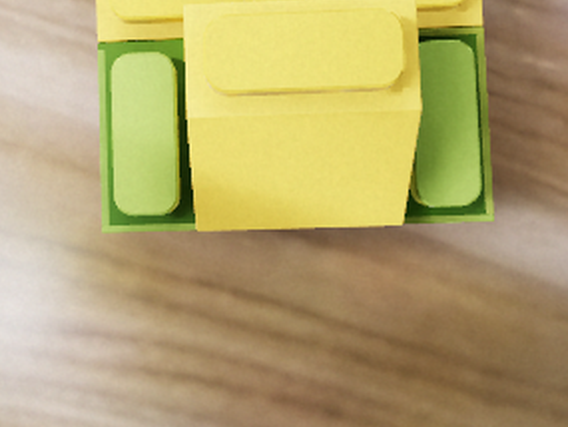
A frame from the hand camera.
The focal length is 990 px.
Where along the depth axis is the point at (282, 10), counting from the camera, in cm? No need to be exact. Format: JSON
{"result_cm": 14}
Estimate how far from the lens the point at (545, 166) is. Report lengths in cm. No need to be exact. Format: JSON
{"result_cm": 22}
Tell me the distance between the point at (144, 76) and the point at (22, 106). Report lengths in cm. No need to be exact. Format: JSON
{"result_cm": 6}
I want to know how far the point at (347, 264) is from the camera. Report lengths in cm. No need to be exact. Format: JSON
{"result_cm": 21}
Distance of the point at (451, 340) from the lens, in cm? No need to be exact. Format: JSON
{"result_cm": 22}
Tell me the distance from the viewpoint to the point at (144, 76). Report lengths in cm. No need to be exact. Format: JSON
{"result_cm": 16}
how far is it the point at (451, 340) to the point at (0, 290)
Report lengths in cm. No need to be exact. Format: JSON
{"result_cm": 10}
